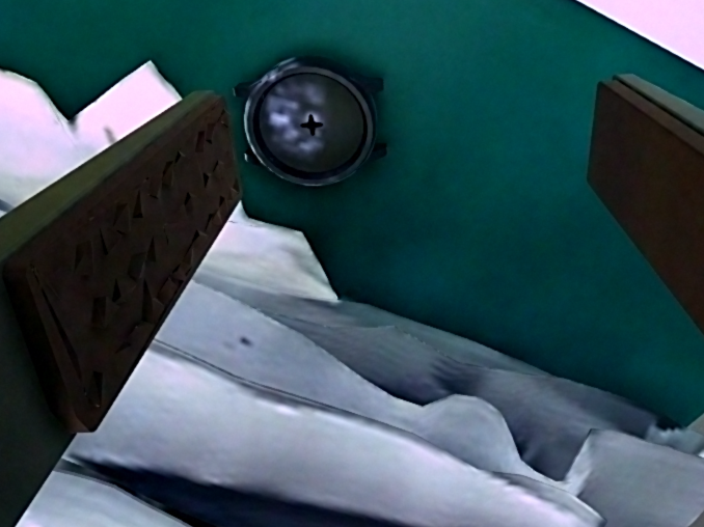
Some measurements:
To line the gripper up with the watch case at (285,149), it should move 47 millimeters to the left and 40 millimeters down.
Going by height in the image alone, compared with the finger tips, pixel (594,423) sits lower.
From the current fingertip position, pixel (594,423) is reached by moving 80 millimeters to the right, 158 millimeters down and 75 millimeters forward.
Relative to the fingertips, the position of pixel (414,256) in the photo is lower.
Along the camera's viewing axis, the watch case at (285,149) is 203 millimeters out.
